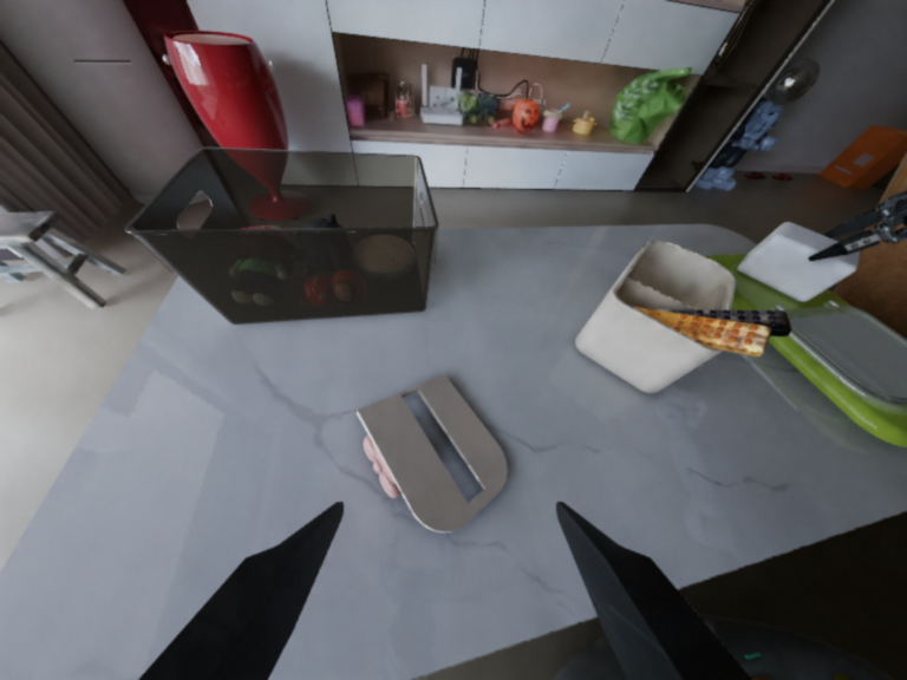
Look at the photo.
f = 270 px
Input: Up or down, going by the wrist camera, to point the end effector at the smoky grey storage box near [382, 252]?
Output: Up.
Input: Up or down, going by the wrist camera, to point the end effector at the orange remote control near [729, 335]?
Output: Up.
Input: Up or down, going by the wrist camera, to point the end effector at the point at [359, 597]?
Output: Down.
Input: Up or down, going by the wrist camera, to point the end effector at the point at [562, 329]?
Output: Up.
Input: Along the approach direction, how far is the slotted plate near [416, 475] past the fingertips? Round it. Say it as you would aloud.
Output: Thirteen centimetres.
